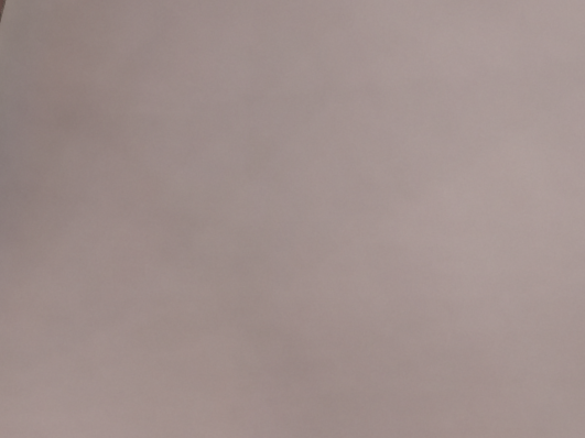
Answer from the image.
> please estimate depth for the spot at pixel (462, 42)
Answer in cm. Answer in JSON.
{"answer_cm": 17.3}
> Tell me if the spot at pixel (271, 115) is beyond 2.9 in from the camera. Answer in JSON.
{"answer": true}
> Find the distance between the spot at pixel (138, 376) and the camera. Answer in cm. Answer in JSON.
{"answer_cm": 18.6}
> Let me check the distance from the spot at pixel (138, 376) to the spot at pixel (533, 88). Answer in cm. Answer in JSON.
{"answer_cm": 7.0}
